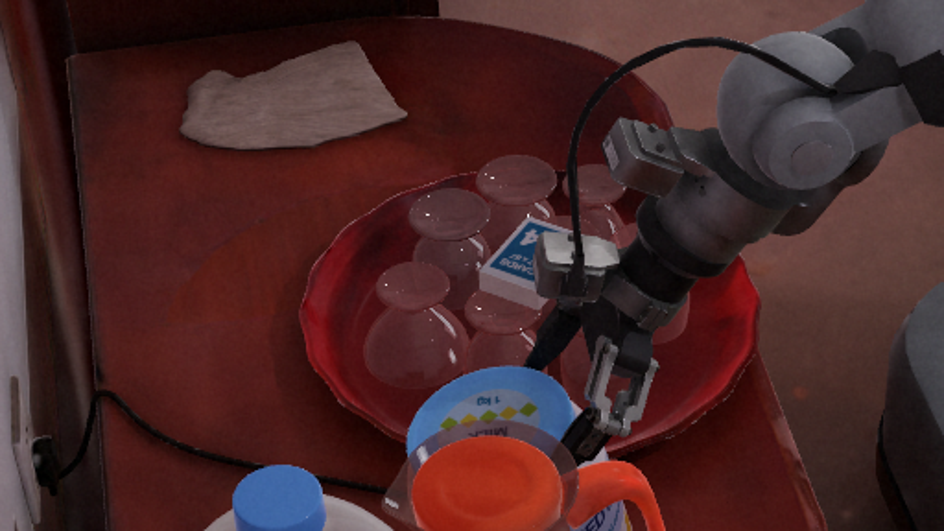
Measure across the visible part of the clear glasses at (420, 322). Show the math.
Real size ≈ 9.9 cm
Opposite edges: (407, 388), (432, 265)
Size in the image = √((432 - 407)² + (388 - 265)²) = 126 px
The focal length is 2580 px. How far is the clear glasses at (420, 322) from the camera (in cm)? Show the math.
Distance = focal length · real size / size in the image = 2580 · 9.9 / 126 = 202.7 cm
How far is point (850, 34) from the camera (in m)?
1.61
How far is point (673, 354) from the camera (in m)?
2.06
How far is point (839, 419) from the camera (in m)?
3.01
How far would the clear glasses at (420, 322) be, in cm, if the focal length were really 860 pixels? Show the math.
Distance = focal length · real size / size in the image = 860 · 9.9 / 126 = 67.6 cm
